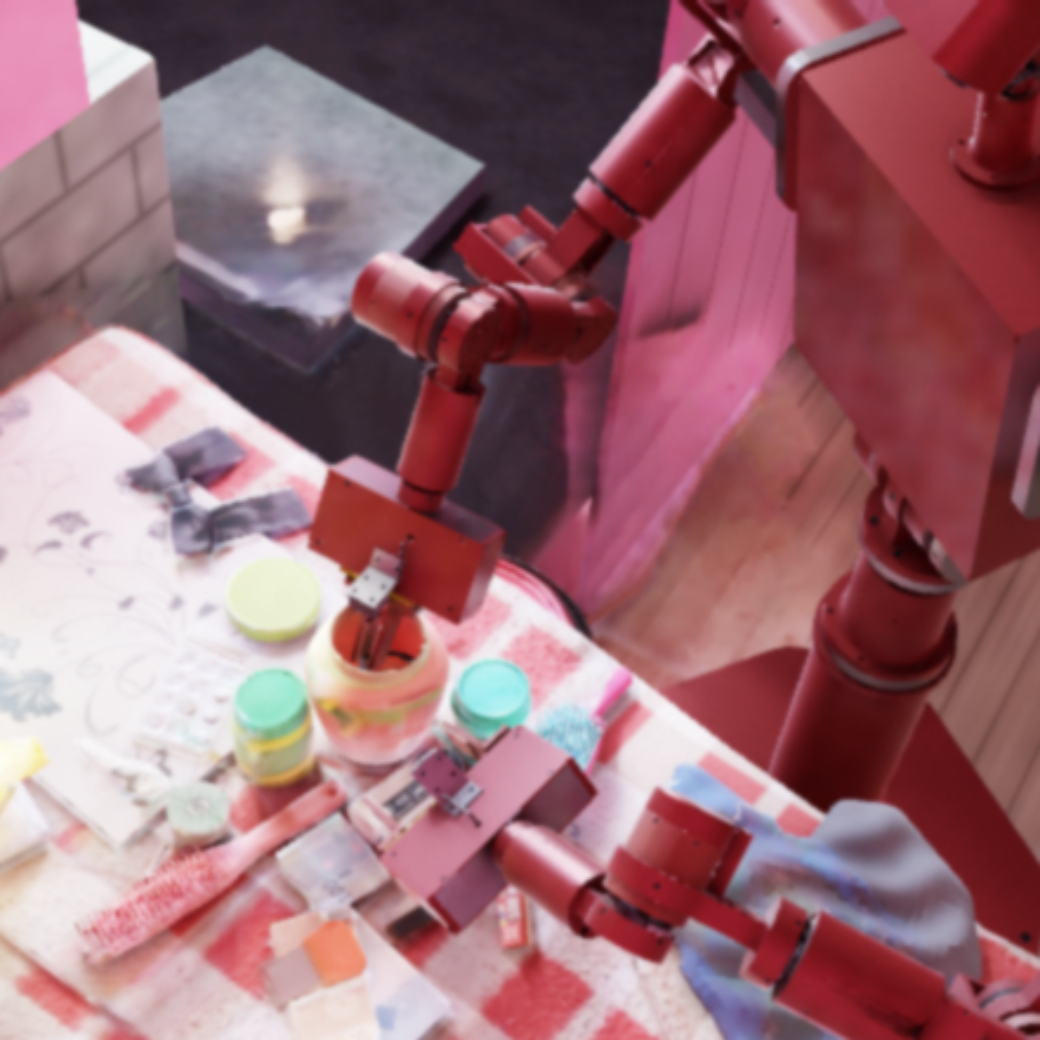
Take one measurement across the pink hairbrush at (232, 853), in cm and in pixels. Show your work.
True size ≈ 23.7 cm
Edge pixels: (80, 950), (342, 785)
Size in the image = √((342 − 80)² + (950 − 785)²) = 310 px
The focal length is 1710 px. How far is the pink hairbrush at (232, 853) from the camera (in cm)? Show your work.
Distance = focal length × true size ÷ size in the image = 1710 × 23.7 ÷ 310 = 130.7 cm
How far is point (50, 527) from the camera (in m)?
1.546
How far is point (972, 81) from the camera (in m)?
1.031
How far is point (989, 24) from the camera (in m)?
1.001
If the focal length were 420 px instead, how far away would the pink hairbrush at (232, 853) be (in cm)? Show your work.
Distance = focal length × true size ÷ size in the image = 420 × 23.7 ÷ 310 = 32.1 cm
